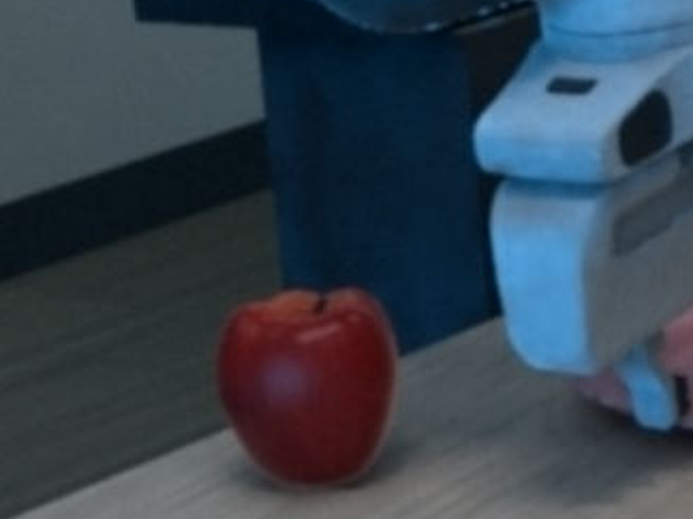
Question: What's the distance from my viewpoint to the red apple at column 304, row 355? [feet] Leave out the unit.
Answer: 4.7

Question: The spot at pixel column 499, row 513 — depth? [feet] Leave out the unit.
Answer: 4.6

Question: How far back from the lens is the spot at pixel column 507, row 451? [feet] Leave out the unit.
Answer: 4.9

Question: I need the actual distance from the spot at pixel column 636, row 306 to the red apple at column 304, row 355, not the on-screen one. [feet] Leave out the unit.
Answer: 0.5

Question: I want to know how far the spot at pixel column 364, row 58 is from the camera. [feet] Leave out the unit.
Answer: 6.0

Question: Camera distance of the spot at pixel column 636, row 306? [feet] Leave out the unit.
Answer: 4.6

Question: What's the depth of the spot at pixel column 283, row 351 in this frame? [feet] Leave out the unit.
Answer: 4.7

